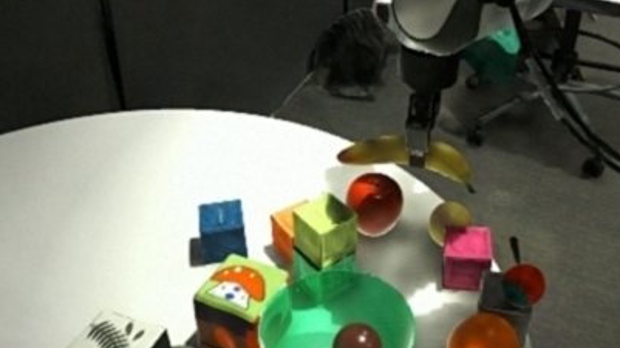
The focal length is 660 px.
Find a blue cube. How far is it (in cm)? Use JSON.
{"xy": [228, 220], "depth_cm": 82.2}
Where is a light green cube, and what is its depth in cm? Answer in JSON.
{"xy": [328, 242], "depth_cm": 73.8}
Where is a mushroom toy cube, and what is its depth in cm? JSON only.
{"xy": [234, 296], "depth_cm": 67.6}
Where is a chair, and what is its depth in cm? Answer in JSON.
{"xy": [569, 59], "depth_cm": 231.4}
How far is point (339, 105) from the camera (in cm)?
258.4
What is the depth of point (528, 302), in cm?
67.8
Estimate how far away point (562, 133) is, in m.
2.419
